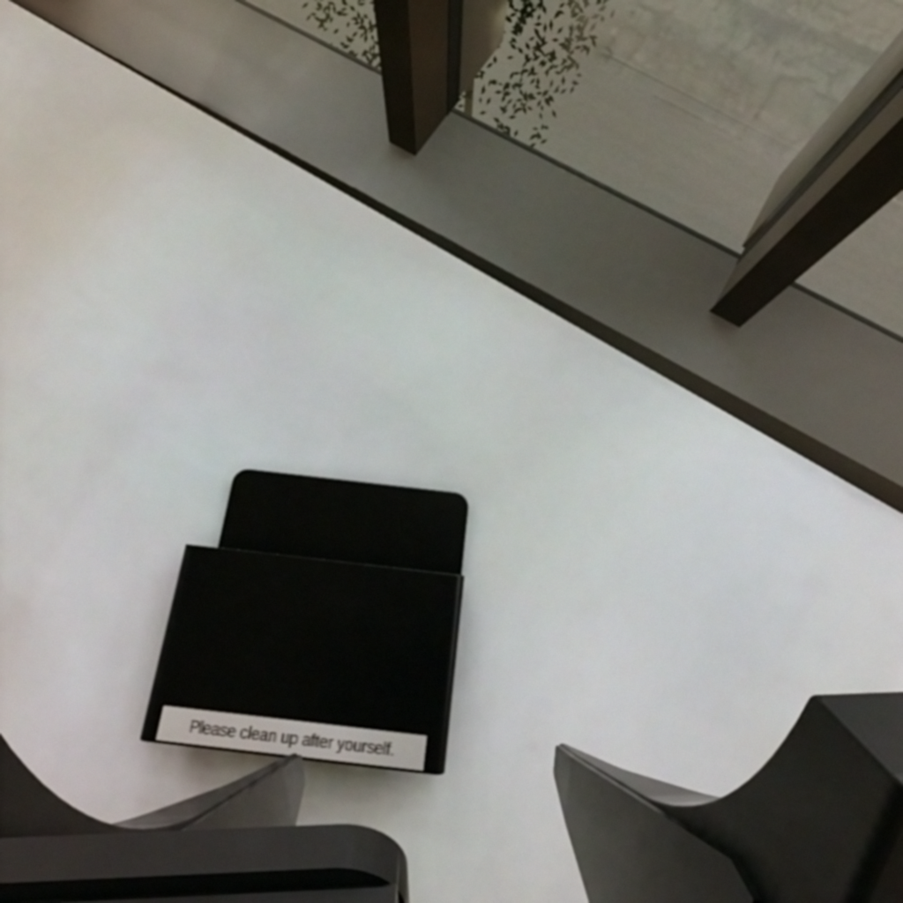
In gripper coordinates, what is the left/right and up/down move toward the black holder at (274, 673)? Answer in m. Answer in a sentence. To line the gripper up with the black holder at (274, 673) in its own frame, it should move 0.064 m to the left and 0.026 m down.
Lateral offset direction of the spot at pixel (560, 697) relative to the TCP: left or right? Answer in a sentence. The spot at pixel (560, 697) lies to the gripper's right.
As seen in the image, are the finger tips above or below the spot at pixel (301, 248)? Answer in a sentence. The finger tips appear below the spot at pixel (301, 248) in the image.
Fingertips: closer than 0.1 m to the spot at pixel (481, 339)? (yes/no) No.
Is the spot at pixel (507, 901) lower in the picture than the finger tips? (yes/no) Yes.
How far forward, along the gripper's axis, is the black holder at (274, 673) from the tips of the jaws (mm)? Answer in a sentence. In the pointing direction, the distance still to close between the jaws and the black holder at (274, 673) is 63 mm.
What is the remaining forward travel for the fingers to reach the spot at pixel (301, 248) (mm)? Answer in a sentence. The forward offset of the spot at pixel (301, 248) from the gripper's fingertips along the gripper's pointing direction is 226 mm.
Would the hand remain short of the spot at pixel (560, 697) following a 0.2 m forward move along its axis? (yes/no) No.
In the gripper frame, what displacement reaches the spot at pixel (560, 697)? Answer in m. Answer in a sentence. Measured from the fingertips in the end effector's frame, the spot at pixel (560, 697) lies 0.062 m to the right, 0.065 m down and 0.082 m forward.
